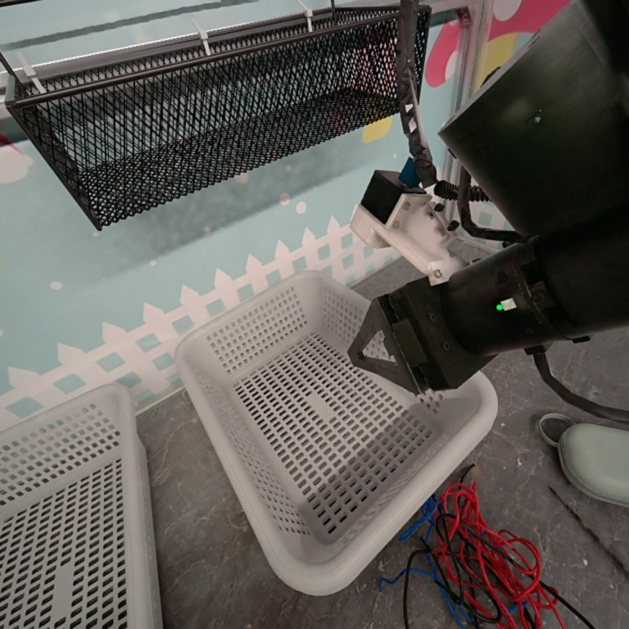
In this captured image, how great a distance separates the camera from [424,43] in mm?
302

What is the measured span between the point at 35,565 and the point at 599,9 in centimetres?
62.3

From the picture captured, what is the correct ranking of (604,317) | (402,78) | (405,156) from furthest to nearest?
(405,156) → (402,78) → (604,317)

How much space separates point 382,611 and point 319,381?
0.26 m

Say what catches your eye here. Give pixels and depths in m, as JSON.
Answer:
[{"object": "white plastic basket", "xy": [141, 558], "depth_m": 0.257}, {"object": "red cable", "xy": [480, 561], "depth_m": 0.256}, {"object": "pale green case", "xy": [587, 445], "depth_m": 0.320}, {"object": "black wire basket", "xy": [18, 106], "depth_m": 0.171}]

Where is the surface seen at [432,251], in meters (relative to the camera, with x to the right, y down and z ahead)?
(0.078, -0.042, 0.197)

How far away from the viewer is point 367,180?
0.58m

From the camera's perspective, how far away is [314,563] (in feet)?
0.75

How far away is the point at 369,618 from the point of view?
0.28 meters

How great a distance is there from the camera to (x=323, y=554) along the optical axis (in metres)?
0.26

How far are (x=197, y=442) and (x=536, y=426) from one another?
1.537 feet

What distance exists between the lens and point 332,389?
0.47 metres

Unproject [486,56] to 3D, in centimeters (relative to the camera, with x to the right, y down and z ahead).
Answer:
(31.3, -47.0, 54.1)

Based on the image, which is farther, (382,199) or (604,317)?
(382,199)

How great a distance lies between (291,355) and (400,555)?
11.78 inches

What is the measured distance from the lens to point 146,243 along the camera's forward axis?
0.42m

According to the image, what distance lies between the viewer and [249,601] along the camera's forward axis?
0.30m

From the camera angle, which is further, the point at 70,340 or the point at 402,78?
the point at 70,340
